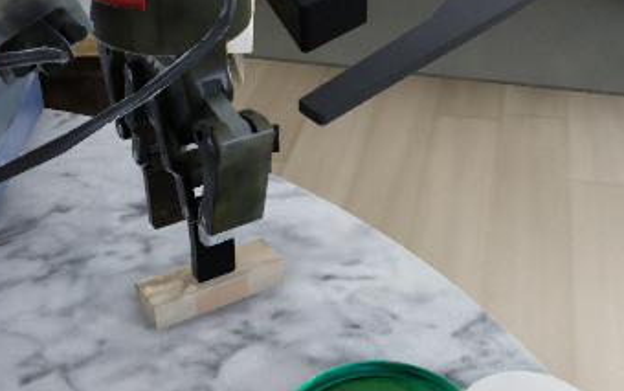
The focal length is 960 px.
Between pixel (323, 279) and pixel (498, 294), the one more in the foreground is pixel (323, 279).
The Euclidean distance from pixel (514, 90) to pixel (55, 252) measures 1.9 m.
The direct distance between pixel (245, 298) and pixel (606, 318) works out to 1.3 m.
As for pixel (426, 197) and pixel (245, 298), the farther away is pixel (426, 197).
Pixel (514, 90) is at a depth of 2.4 m.
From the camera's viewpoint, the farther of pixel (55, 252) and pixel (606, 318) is pixel (606, 318).
